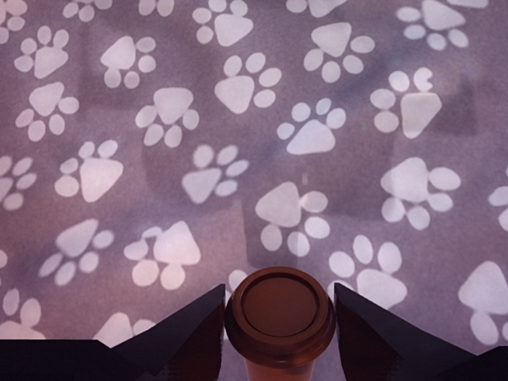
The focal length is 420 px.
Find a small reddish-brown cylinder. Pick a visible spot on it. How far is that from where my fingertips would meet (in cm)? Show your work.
Where the fingertips would meet: pixel (279, 302), depth ≈ 12.3 cm
Small reddish-brown cylinder: pixel (277, 343), depth ≈ 10.4 cm
Ahead = object depth - fingertip depth = 10.4 - 12.3 = -1.9 cm
Right of the fingertips ≈ -0.1 cm
Down from the fingertips ≈ 0.4 cm
Total distance = √(ahead² + right² + down²) = √((-1.9)² + (-0.1)² + 0.4²) = 1.9 cm
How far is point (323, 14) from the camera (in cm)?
21.0
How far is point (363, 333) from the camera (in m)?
0.093
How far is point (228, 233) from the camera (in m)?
0.176
